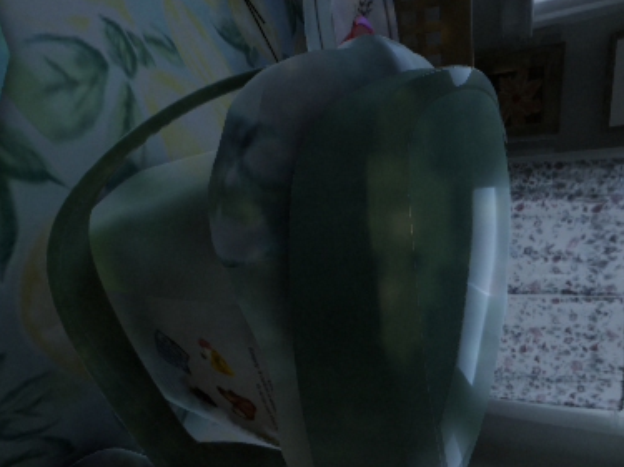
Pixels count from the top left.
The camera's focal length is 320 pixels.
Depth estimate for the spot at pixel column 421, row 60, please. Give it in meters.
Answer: ~0.134 m
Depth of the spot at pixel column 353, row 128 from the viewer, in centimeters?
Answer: ~7.8 cm
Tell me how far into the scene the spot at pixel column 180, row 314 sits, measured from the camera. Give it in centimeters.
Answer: ~14.7 cm
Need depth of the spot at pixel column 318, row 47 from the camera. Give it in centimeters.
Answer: ~39.2 cm
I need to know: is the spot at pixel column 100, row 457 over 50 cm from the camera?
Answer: Nope
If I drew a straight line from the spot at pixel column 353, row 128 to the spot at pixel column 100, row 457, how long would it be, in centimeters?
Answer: ~23.8 cm
